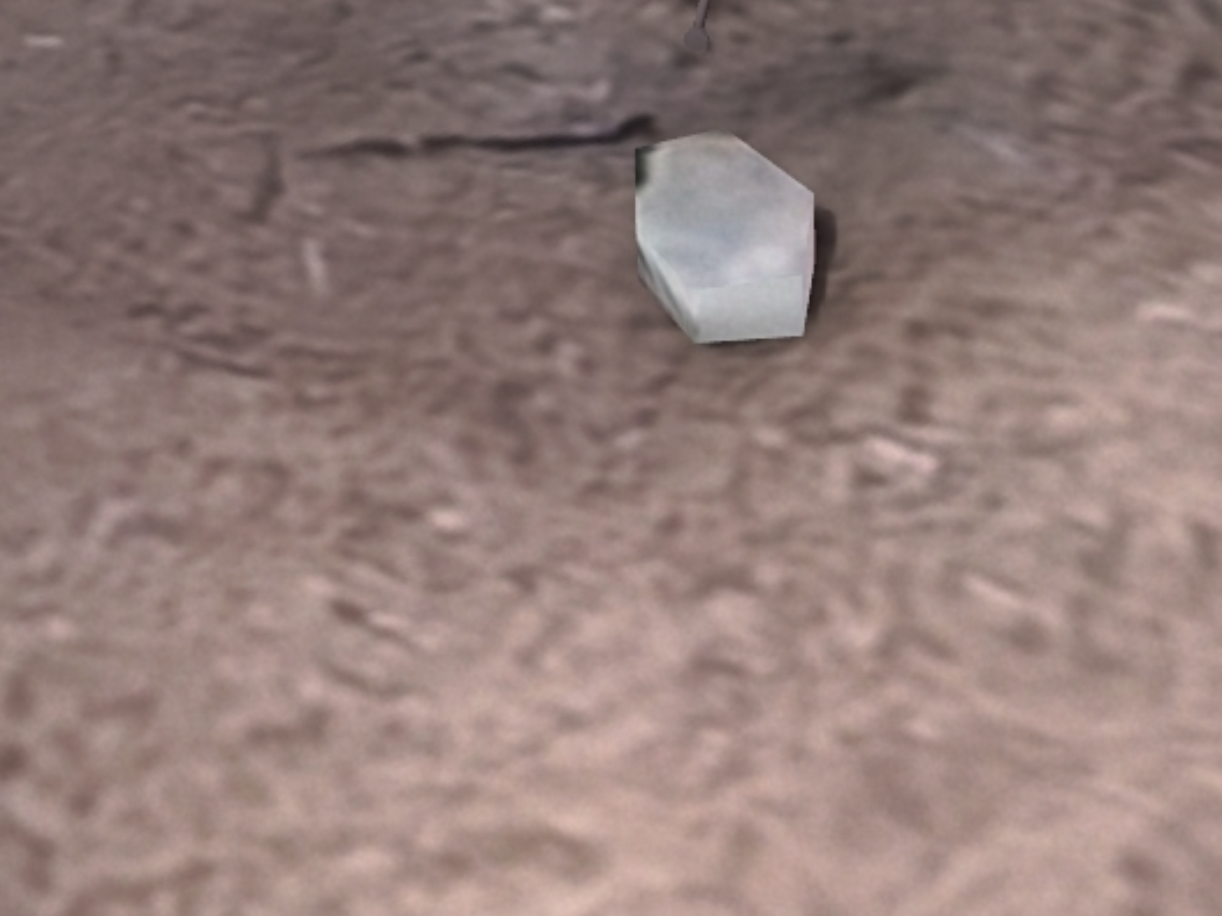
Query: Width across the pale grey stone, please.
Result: 33 millimetres
